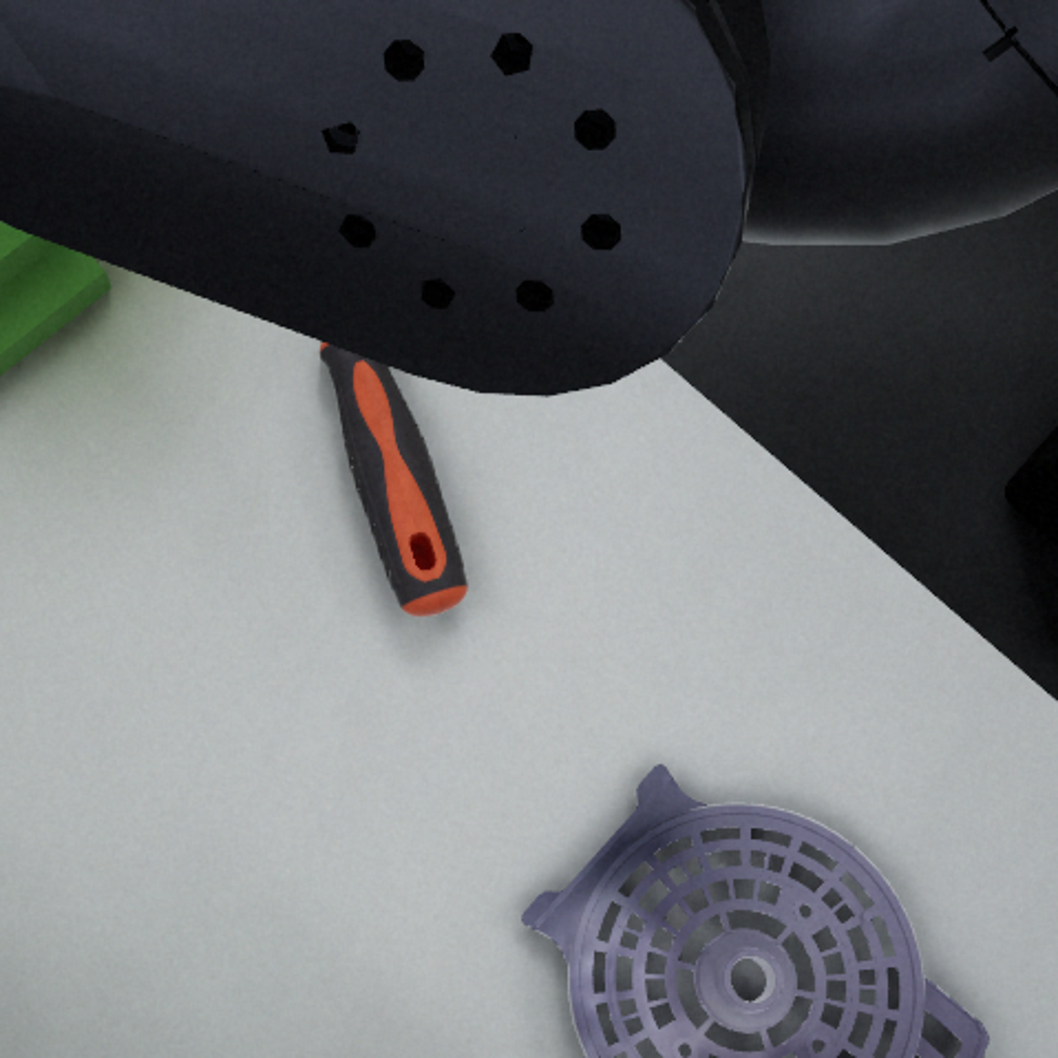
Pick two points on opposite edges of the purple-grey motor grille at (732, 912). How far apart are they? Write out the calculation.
Physical size ≈ 12.4 cm
Edge pixels: (525, 912), (905, 912)
Size in the image = 905 - 525 = 380 px
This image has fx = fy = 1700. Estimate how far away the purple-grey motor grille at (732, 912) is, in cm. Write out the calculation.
Depth = focal length × physical size / size in the image = 1700 × 12.4 / 380 = 55.5 cm
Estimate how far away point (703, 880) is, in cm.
56.1
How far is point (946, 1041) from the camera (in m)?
0.572
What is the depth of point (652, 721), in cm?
58.6
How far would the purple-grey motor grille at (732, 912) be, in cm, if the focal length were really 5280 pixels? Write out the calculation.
Depth = focal length × physical size / size in the image = 5280 × 12.4 / 380 = 172.3 cm
